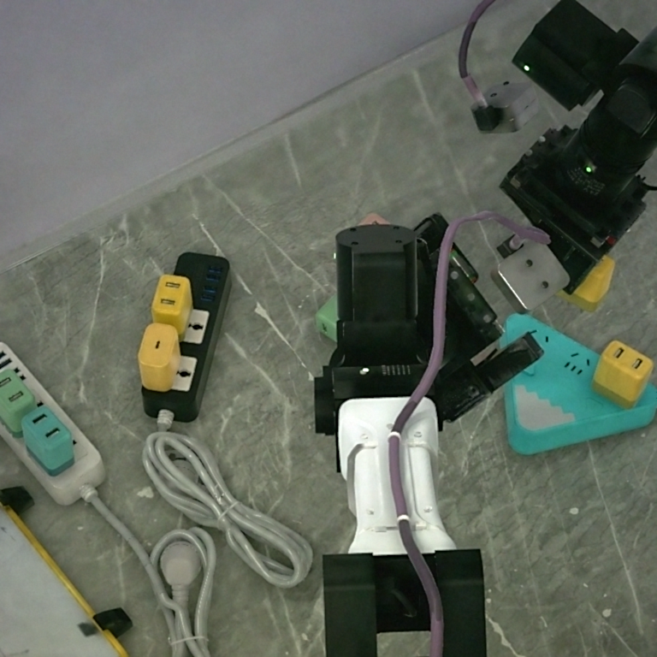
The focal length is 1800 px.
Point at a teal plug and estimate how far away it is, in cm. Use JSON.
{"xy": [50, 451], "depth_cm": 147.4}
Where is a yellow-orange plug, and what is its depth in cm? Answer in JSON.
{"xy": [155, 375], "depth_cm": 153.3}
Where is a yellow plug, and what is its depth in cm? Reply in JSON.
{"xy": [171, 293], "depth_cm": 155.5}
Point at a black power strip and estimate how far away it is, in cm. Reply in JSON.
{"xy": [174, 404], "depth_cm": 155.0}
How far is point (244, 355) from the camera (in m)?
1.611
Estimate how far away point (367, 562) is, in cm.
100.2
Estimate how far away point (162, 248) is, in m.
1.675
